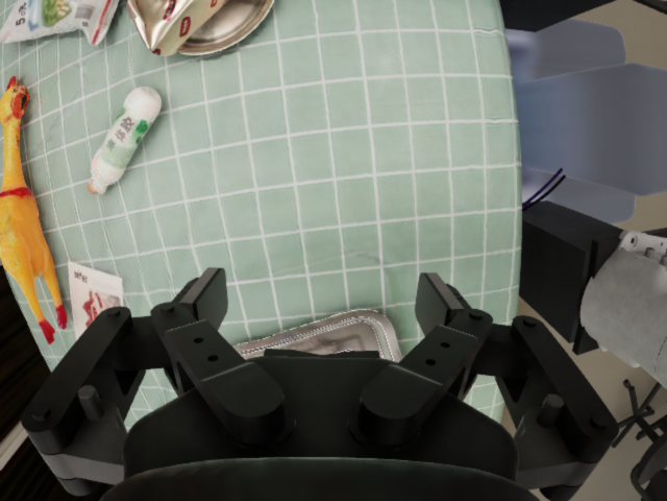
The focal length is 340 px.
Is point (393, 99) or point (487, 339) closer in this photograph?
point (487, 339)

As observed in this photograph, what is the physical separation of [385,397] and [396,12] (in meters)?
0.34

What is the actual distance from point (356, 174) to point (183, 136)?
177 mm

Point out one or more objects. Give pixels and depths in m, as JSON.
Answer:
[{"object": "white green bottle", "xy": [127, 124], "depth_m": 0.270}, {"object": "orange rubber chicken", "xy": [26, 239], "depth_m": 0.289}]

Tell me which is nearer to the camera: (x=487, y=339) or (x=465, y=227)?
(x=487, y=339)

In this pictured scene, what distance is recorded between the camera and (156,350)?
3.88 inches

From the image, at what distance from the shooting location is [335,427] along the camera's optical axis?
2.47 inches

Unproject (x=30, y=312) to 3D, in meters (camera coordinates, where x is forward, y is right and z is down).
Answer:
(0.373, -0.458, 0.094)

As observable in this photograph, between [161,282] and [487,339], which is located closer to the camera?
[487,339]

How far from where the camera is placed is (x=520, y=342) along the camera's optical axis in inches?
3.67

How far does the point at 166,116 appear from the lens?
0.30m

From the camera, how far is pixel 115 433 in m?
0.06

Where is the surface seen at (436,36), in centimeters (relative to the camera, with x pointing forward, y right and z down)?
(28.1, 10.0, -21.0)

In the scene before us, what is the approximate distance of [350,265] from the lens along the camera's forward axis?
1.163 feet

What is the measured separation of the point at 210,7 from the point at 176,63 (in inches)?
2.88

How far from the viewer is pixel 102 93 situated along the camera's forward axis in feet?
0.94

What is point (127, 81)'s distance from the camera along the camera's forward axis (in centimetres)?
28.2

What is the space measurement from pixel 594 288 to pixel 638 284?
6.4 cm
